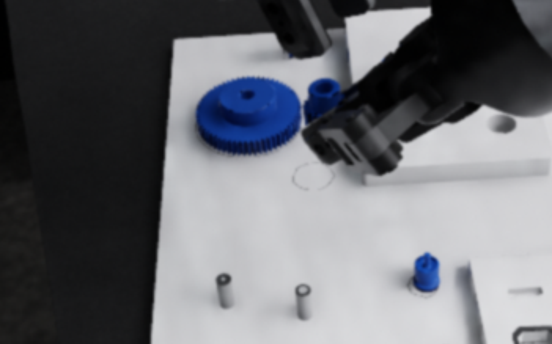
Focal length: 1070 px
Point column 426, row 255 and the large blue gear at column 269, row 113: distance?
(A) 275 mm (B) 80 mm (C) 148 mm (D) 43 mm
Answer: (C)
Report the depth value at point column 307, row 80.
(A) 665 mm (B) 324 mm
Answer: (A)
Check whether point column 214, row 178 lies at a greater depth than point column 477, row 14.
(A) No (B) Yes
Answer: (B)
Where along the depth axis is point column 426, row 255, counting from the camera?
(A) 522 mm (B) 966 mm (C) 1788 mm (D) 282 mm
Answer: (A)
